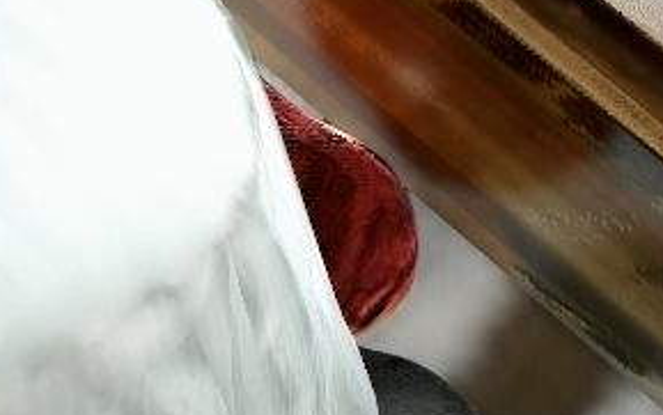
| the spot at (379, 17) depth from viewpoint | 144 cm |
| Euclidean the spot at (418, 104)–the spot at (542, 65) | 11 cm |
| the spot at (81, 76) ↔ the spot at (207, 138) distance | 3 cm |
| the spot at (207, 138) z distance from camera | 75 cm |
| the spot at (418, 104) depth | 146 cm |
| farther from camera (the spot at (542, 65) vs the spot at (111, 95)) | the spot at (542, 65) |
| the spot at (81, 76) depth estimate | 75 cm |
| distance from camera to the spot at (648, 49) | 132 cm |
